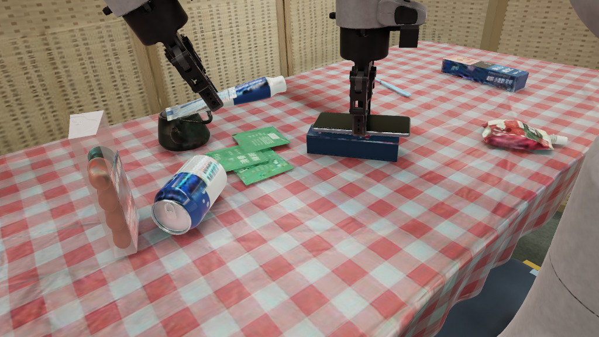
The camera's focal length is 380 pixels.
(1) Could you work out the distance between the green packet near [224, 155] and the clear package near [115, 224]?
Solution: 25.8 cm
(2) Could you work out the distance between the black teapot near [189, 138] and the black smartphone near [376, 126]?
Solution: 33.7 cm
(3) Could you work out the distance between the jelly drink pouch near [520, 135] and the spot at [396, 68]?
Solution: 52.4 cm
